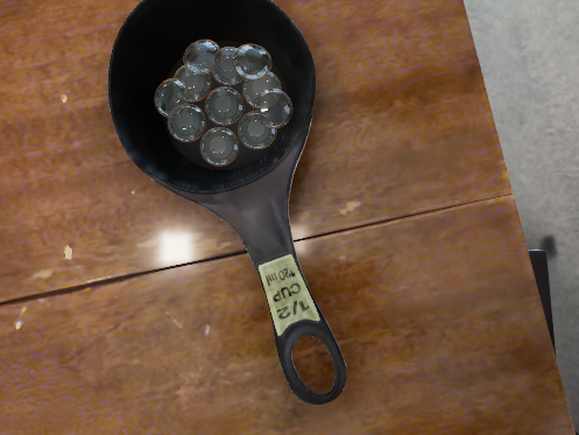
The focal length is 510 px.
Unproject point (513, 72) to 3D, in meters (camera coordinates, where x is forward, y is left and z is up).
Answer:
(0.978, -0.439, 0.285)

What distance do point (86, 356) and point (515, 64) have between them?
0.986 meters

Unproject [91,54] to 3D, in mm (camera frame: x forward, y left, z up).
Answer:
(236, 94, 78)

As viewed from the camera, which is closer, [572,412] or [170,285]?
[170,285]

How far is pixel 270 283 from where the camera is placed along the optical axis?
0.192 metres

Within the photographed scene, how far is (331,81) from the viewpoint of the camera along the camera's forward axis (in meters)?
0.230

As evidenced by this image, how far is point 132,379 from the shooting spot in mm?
233

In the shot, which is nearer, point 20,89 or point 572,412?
point 20,89

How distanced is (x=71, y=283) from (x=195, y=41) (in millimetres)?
125

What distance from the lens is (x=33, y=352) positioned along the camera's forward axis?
235mm

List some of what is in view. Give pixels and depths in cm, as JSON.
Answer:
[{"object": "glass pebble", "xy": [219, 110], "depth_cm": 22.2}]

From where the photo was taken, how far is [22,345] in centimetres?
23.6

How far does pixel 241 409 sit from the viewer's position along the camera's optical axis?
0.756 ft

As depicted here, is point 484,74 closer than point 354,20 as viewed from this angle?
No

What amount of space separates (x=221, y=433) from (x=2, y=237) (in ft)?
0.442

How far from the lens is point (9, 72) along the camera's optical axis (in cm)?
23.8

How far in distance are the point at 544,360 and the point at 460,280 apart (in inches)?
1.92

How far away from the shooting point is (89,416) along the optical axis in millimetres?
234
